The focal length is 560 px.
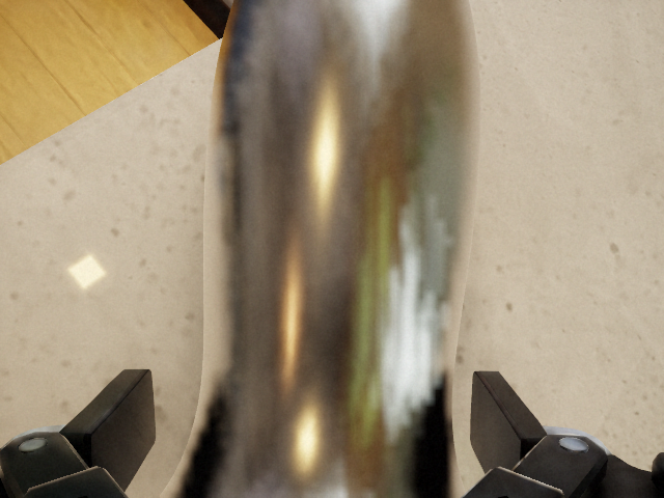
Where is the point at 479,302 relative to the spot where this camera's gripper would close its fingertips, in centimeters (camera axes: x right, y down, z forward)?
(6.1, -1.9, 4.9)

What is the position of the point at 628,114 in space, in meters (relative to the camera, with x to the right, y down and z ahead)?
(0.135, -0.061, 0.254)

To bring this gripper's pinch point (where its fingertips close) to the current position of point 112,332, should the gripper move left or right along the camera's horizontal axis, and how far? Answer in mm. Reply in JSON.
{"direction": "left", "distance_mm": 69}

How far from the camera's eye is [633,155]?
9.69 inches

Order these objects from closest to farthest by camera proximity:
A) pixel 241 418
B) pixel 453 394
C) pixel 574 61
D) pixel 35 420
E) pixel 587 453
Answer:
pixel 587 453
pixel 241 418
pixel 35 420
pixel 453 394
pixel 574 61

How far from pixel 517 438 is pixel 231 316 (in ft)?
0.224

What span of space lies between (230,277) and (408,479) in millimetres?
61

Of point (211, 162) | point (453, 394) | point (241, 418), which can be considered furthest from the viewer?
point (453, 394)

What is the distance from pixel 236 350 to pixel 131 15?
1395mm

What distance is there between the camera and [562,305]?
0.709 ft

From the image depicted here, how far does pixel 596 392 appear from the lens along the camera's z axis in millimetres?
206

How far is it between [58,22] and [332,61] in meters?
1.388

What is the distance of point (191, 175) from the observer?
0.692ft

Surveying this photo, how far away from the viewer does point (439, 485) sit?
0.122 meters

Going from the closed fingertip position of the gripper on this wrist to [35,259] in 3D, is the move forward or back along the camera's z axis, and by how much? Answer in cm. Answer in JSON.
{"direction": "forward", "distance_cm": 3.0}

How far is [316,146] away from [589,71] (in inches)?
7.35

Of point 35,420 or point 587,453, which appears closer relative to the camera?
point 587,453

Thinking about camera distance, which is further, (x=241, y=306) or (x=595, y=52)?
(x=595, y=52)

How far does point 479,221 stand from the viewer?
22.3 cm

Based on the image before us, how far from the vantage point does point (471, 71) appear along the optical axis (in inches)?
6.21

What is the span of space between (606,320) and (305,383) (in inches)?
5.84

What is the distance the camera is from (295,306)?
125 mm

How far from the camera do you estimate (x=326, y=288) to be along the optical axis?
125 mm

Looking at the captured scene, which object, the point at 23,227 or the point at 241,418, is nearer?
the point at 241,418

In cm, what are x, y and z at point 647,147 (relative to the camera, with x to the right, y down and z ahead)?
(14.1, -4.5, 24.9)

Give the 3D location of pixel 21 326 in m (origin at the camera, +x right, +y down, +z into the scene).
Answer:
(-0.103, 0.026, 0.184)

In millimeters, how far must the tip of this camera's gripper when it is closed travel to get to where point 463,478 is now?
68
